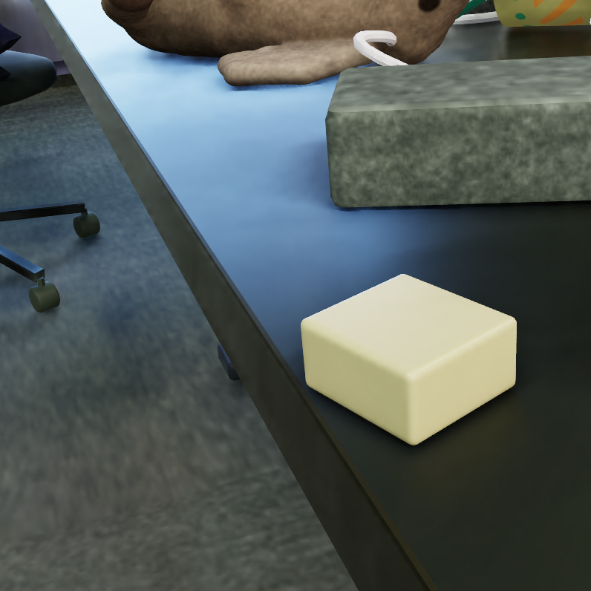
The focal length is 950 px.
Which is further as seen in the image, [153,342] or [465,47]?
[153,342]

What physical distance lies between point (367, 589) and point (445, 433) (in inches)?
1.28

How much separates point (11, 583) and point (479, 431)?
1159mm

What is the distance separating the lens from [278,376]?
21.3cm

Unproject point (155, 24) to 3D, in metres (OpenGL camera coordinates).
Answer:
(-0.070, 0.135, -0.474)

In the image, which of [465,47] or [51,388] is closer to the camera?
[465,47]

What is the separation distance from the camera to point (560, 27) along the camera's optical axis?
0.490 meters

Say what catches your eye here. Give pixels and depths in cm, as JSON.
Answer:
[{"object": "yellow block", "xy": [414, 366], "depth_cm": 17.2}, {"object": "grey block", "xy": [554, 143], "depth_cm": 26.7}, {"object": "brown plushie", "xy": [234, 9], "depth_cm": 44.5}, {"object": "white cable", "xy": [361, 36], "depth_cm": 38.9}]

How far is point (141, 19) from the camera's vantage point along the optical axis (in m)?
0.463

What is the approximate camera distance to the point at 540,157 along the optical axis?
0.885 feet

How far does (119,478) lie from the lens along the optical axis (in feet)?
4.569

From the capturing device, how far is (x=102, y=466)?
142.2cm

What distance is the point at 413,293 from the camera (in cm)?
19.7

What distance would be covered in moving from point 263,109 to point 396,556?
0.269 m

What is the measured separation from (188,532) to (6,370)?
598 mm

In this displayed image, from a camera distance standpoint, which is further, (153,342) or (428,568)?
(153,342)

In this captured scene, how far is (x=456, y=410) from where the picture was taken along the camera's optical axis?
181 mm

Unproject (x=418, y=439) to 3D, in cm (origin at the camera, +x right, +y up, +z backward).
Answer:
(2.3, -2.7, -17.6)
